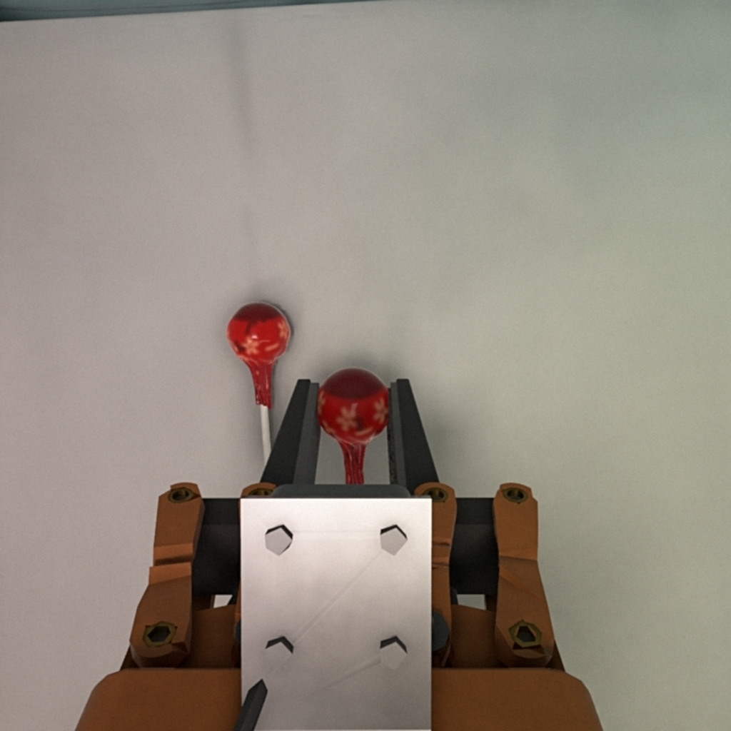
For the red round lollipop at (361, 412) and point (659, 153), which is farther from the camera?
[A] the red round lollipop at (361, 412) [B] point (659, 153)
[B]
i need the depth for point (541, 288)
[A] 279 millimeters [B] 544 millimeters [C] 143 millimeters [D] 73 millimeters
[A]
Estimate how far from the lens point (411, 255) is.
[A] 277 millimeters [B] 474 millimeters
[A]
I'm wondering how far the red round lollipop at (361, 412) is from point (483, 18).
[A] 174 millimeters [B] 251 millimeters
[A]
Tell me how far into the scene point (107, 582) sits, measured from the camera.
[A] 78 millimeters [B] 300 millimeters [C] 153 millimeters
[B]
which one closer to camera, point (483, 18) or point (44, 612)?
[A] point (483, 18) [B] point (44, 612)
[A]
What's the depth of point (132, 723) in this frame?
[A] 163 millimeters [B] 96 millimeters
[B]
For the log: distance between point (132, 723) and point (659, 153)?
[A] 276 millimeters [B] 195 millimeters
[A]
